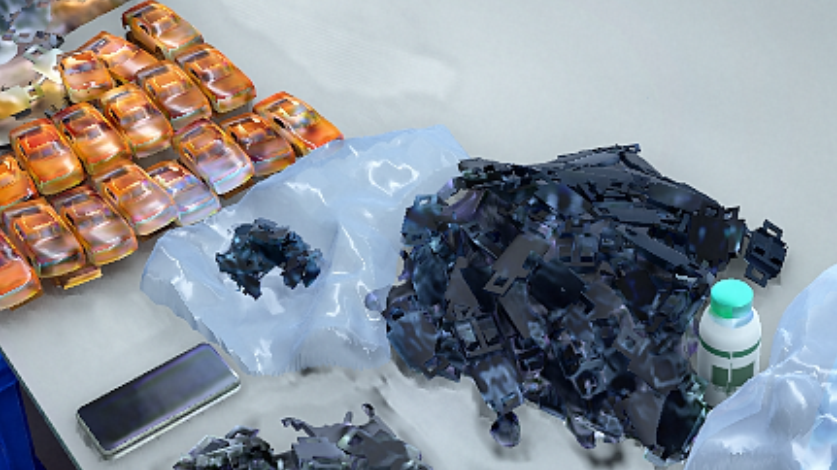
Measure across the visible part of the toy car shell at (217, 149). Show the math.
Physical span ≈ 6.0 cm
Edges: (194, 173), (230, 137)
Apparent span = √((230 − 194)² + (173 − 137)²) = 51 px
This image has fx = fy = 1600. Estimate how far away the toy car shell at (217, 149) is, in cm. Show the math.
Distance from the camera = focal length × physical span / apparent span = 1600 × 6.0 / 51 = 188.2 cm
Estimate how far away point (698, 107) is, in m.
1.932
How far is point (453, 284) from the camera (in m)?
1.671
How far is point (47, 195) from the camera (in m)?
1.926
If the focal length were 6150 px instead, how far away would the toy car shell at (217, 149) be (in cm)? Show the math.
Distance from the camera = focal length × physical span / apparent span = 6150 × 6.0 / 51 = 723.5 cm
